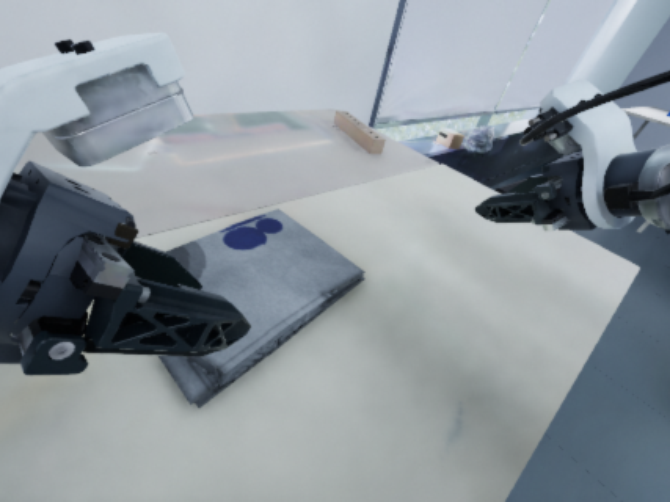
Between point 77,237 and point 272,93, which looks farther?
point 272,93

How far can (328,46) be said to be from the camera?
985 millimetres

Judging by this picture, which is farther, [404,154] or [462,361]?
[404,154]

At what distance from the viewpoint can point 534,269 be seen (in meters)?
0.446

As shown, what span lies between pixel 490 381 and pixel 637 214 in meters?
0.179

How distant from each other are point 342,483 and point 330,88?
3.789ft

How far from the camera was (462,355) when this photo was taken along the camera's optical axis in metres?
0.305

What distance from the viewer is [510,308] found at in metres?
0.371

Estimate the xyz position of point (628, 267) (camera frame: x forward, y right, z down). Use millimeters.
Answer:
(499, 473, 26)

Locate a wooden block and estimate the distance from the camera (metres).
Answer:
(360,137), 0.697 metres

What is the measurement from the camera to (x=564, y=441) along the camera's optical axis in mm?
1063

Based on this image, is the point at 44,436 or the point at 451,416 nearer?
the point at 44,436

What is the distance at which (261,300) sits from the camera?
0.276 metres

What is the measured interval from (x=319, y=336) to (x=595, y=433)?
1.379 metres

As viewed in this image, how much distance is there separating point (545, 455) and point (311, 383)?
1186 mm

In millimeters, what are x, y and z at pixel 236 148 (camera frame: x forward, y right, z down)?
(573, -191, -198)

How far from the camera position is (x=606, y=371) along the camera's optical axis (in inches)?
52.81

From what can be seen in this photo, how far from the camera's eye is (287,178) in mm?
520
